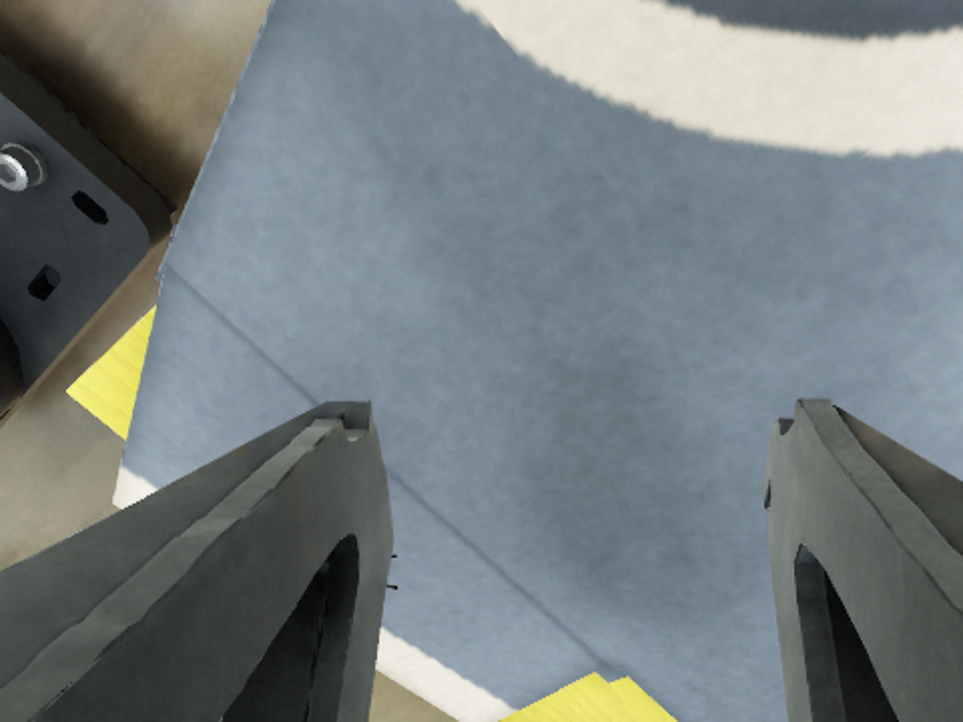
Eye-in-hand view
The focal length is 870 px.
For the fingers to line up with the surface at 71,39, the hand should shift one hundred forty-four millimetres left.
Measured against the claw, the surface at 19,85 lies left.
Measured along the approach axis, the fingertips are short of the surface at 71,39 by one hundred eighty-seven millimetres.
